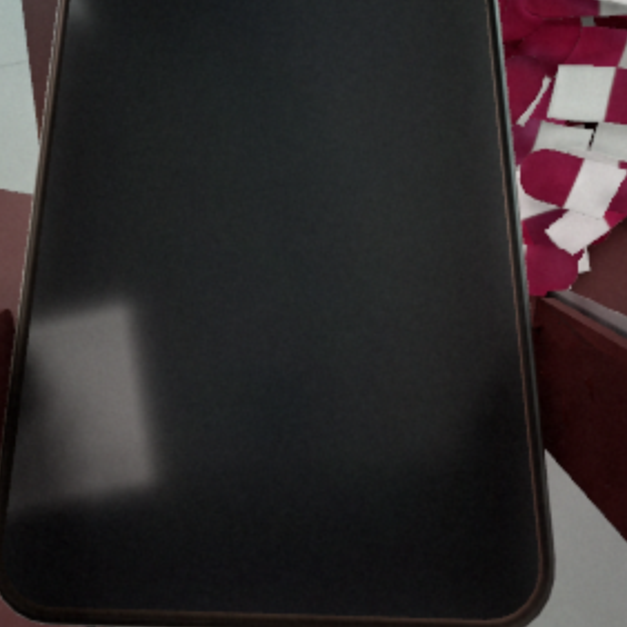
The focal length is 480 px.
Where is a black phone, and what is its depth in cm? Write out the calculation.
Pixel: (176, 443)
Edge pixels: (22, 289), (526, 289)
Span in pixels = 526 − 22 = 504 px
Actual span ≈ 7.8 cm
Distance from the camera = focal length × actual span ÷ span in pixels = 480 × 7.8 ÷ 504 = 7.4 cm
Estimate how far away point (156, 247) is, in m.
0.076
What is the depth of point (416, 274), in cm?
7.4
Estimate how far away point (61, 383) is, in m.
0.072
